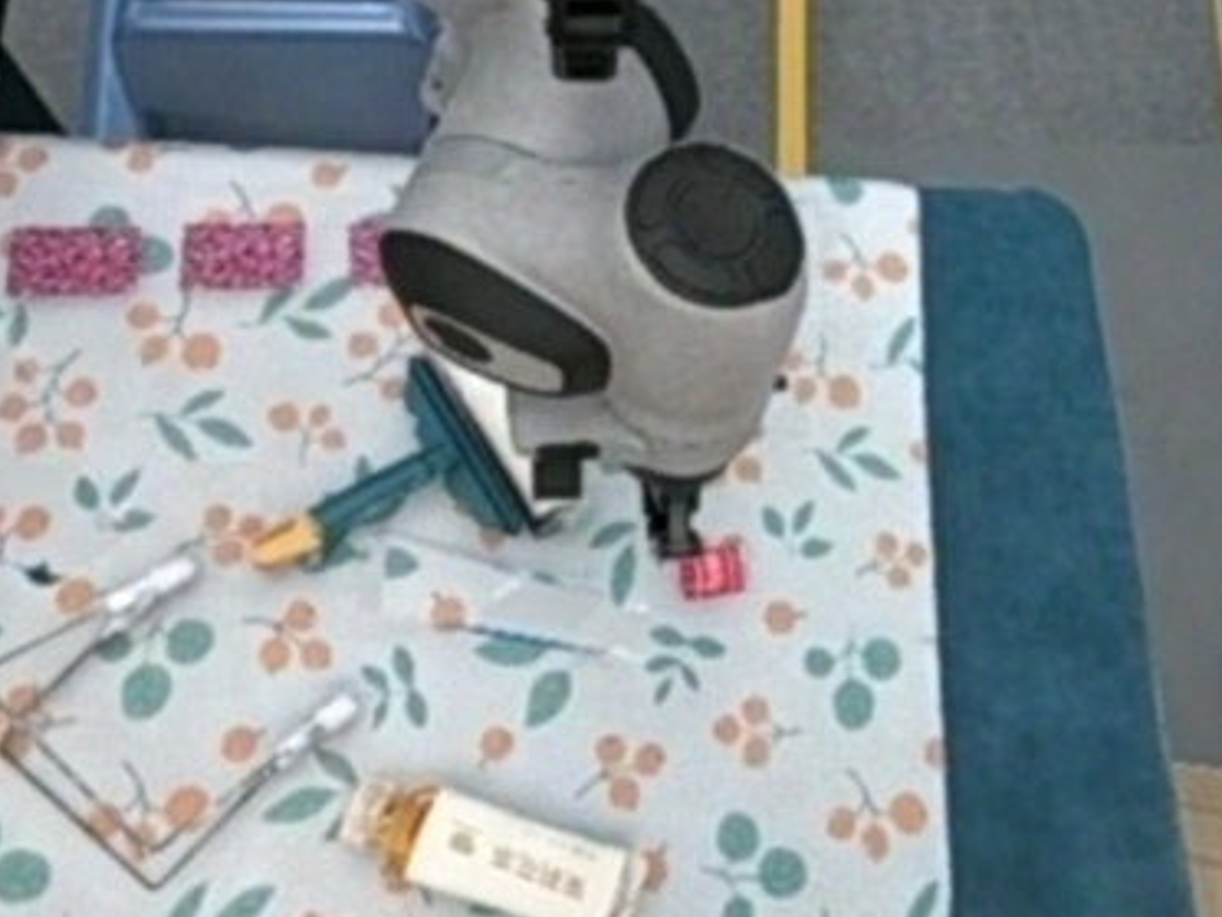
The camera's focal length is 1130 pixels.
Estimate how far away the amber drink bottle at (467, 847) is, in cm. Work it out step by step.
Actual size: about 16.9 cm
Opposite edges: (375, 816), (633, 904)
Size in pixels = sqrt((633 - 375)^2 + (904 - 816)^2) = 273 px
Distance = focal length * actual size / size in pixels = 1130 * 16.9 / 273 = 70.0 cm
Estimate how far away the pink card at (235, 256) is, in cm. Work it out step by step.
Actual size: about 8.8 cm
Opposite edges: (180, 256), (304, 256)
Size in pixels = 304 - 180 = 124 px
Distance = focal length * actual size / size in pixels = 1130 * 8.8 / 124 = 80.2 cm
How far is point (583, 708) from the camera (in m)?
0.788
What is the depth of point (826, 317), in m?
0.920
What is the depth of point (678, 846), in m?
0.767
